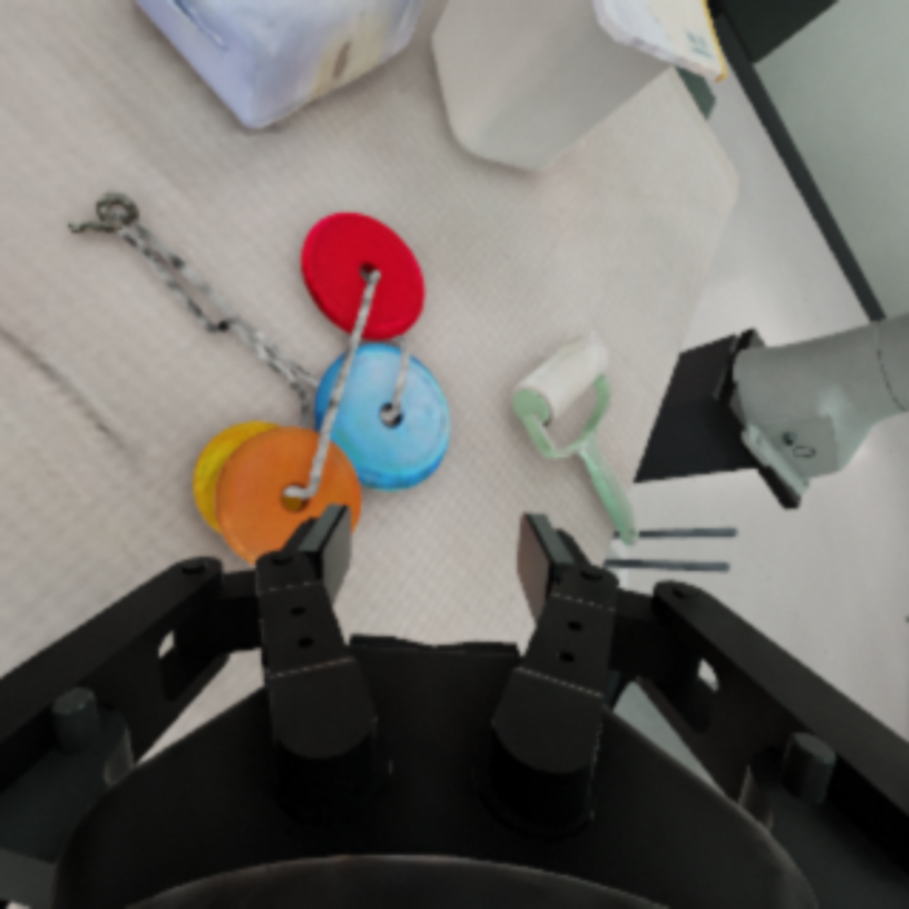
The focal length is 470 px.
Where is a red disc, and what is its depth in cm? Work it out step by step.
Position in the image: (342, 234)
Edge pixels: (312, 226), (413, 326)
Size in pixels = √((413 - 312)² + (326 - 226)²) = 142 px
Real size ≈ 9.8 cm
Depth = focal length · real size / size in pixels = 470 · 9.8 / 142 = 32.4 cm
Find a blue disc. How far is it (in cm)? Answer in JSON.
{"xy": [356, 413], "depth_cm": 32.2}
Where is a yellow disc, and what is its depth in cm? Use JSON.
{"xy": [242, 430], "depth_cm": 28.0}
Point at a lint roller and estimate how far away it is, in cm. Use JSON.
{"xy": [532, 401], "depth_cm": 39.0}
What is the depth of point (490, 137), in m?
0.417
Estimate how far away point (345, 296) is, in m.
0.330
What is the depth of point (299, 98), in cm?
33.0
